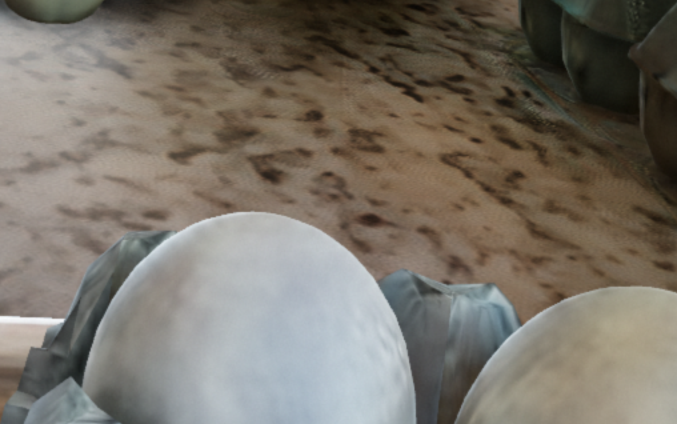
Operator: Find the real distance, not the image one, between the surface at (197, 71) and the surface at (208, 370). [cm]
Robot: Around 29.0 centimetres
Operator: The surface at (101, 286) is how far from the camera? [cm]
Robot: Around 17.4 centimetres
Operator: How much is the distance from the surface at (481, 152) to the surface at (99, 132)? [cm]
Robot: Around 12.1 centimetres
